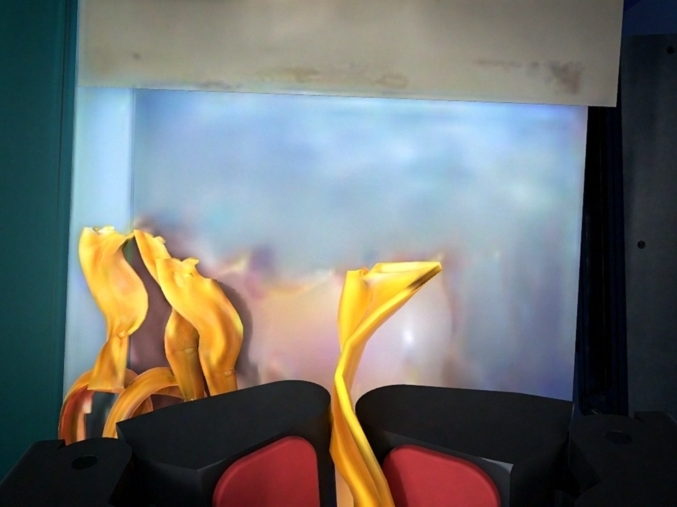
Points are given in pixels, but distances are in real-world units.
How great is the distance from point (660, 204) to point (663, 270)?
3.16 inches

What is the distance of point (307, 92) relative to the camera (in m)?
0.417

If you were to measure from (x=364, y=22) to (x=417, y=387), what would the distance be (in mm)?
309

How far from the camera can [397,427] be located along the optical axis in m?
0.154

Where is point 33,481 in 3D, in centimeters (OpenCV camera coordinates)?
(-6.8, 5.1, 13.7)

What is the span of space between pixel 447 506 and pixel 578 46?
1.163 ft

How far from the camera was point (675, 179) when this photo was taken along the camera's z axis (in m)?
0.751

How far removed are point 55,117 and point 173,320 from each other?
16.8 centimetres

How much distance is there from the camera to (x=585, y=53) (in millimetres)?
408

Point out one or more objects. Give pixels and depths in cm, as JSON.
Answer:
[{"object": "twisted yellow-orange strip", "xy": [367, 303], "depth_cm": 18.9}]

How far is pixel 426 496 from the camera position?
0.148 meters

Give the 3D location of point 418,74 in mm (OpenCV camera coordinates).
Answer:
(54, -121, 413)

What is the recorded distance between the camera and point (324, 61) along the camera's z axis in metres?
0.416

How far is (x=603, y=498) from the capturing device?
0.400ft

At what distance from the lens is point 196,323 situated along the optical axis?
1.305 feet

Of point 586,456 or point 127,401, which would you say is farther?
point 127,401

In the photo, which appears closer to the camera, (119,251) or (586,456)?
(586,456)

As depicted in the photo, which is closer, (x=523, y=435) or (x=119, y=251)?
(x=523, y=435)
